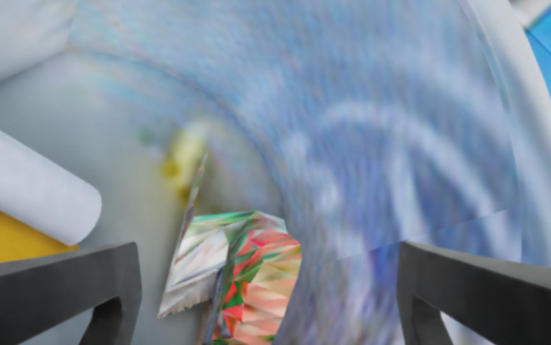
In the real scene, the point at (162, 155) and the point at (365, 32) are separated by 0.133 m, point to point.
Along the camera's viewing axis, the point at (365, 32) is 0.223 m out.
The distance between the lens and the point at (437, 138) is 0.200 m.
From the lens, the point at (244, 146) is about 0.310 m away.
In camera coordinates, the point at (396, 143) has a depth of 0.220 m.
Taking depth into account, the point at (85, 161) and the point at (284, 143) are 0.107 m apart.
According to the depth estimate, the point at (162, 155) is 0.296 m from the camera.
